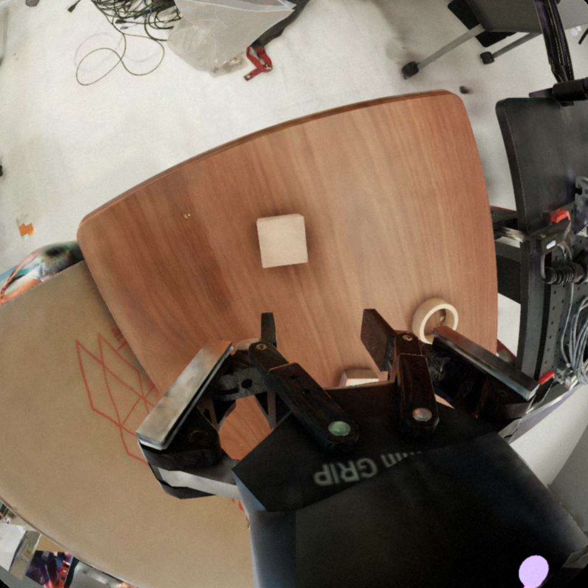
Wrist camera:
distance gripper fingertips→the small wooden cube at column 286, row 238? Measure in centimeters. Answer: approximately 5.4 centimeters
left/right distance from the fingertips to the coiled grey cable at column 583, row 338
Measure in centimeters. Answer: right by 43.6 centimeters
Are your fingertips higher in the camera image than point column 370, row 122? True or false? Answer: false
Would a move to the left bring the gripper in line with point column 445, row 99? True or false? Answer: false
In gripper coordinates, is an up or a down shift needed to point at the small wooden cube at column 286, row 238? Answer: up
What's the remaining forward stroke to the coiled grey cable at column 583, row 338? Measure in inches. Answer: approximately 1.1 inches
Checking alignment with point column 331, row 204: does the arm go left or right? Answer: right
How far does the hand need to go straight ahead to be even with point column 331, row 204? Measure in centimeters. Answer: approximately 4.4 centimeters
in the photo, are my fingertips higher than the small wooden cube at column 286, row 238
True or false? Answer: false
